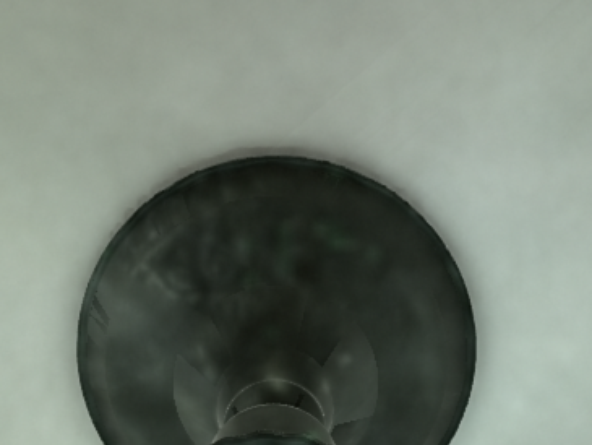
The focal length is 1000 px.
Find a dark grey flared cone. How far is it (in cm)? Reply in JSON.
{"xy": [317, 413], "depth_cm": 19.5}
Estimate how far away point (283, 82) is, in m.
0.231
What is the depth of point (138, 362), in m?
0.225
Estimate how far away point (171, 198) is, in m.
0.231
